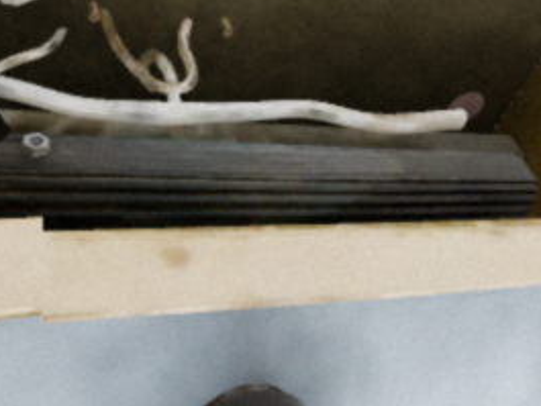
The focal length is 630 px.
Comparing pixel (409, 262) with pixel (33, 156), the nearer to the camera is pixel (409, 262).
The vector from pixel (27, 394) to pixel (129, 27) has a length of 14.4 in.
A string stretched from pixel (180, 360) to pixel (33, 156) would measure 8.0 in.
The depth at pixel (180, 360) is 13.7 in.
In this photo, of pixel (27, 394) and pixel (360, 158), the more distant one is pixel (360, 158).
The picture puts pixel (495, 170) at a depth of 24.2 in.
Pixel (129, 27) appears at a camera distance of 22.9 in.
